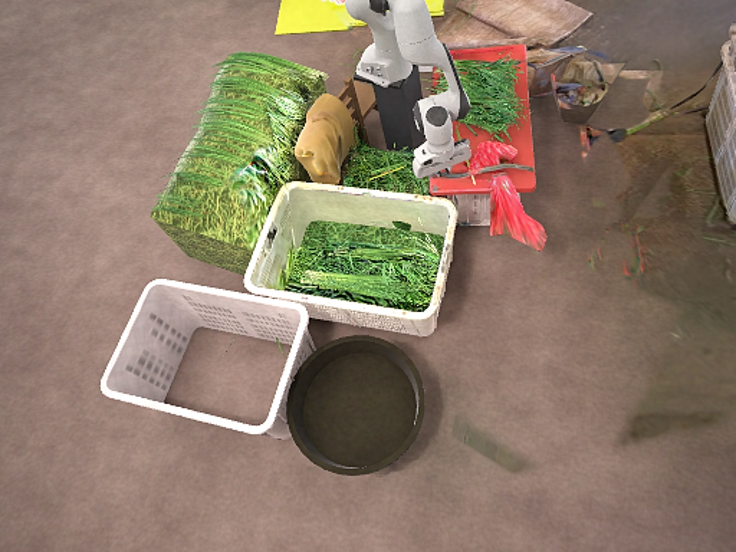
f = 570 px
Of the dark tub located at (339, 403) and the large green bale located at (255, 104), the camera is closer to the dark tub.
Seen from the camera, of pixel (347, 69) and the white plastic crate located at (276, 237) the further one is pixel (347, 69).
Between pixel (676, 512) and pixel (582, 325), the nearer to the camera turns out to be pixel (676, 512).
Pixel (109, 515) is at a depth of 2.0m.
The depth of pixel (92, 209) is 2.7m.
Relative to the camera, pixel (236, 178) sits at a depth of 2.1m.
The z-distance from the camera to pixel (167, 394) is 2.2m.
